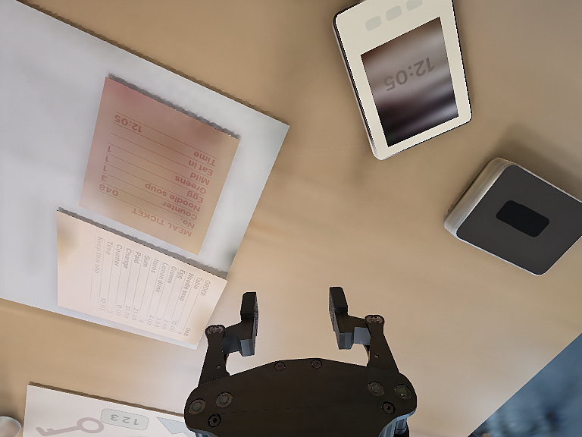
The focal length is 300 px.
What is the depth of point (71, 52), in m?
0.167
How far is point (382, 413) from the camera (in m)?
0.111
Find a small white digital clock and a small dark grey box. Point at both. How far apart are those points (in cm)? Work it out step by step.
Small white digital clock: pixel (405, 58), depth ≈ 17.1 cm
Small dark grey box: pixel (542, 212), depth ≈ 20.5 cm
Offset across the image ≈ 13.7 cm
Depth offset = 20.5 - 17.1 = 3.4 cm
Distance = √(offset across the image² + depth offset²) = √(13.7² + 3.4²) = 14.1 cm
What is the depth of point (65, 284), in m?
0.228
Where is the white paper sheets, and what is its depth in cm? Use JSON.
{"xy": [39, 114], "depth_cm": 18.0}
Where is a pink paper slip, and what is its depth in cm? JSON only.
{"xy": [168, 170], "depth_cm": 19.5}
